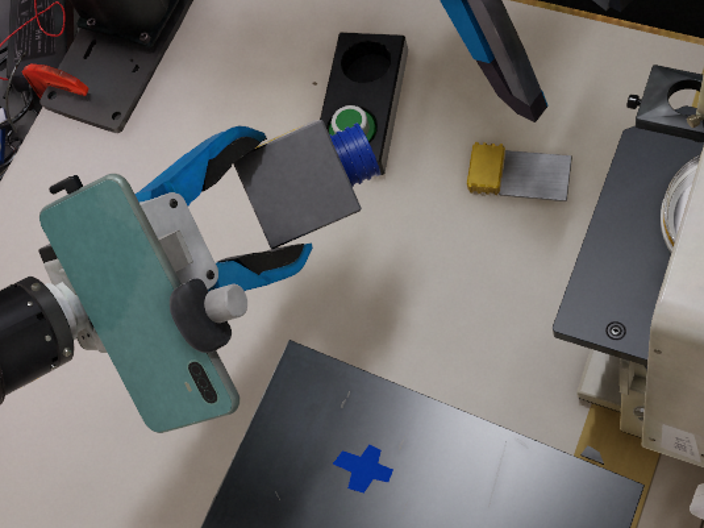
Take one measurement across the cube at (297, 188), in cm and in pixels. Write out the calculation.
Actual span ≈ 7.1 cm
Edge pixels: (275, 137), (316, 230)
Span in the image = √((316 − 275)² + (230 − 137)²) = 102 px
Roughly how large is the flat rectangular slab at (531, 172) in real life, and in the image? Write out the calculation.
Actual span ≈ 8.4 cm
Edge pixels: (469, 167), (569, 176)
Span in the image = √((569 − 469)² + (176 − 167)²) = 100 px
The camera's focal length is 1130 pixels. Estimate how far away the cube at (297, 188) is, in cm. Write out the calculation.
Distance from the camera = focal length × actual span ÷ span in the image = 1130 × 7.1 ÷ 102 = 78.7 cm
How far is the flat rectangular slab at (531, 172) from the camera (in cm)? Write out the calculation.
Distance from the camera = focal length × actual span ÷ span in the image = 1130 × 8.4 ÷ 100 = 94.9 cm
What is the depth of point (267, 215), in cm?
79.6
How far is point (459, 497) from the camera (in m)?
0.723
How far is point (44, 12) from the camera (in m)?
1.264
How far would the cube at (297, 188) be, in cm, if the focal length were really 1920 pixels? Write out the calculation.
Distance from the camera = focal length × actual span ÷ span in the image = 1920 × 7.1 ÷ 102 = 133.6 cm
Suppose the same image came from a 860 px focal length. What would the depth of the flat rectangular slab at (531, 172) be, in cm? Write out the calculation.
Distance from the camera = focal length × actual span ÷ span in the image = 860 × 8.4 ÷ 100 = 72.2 cm
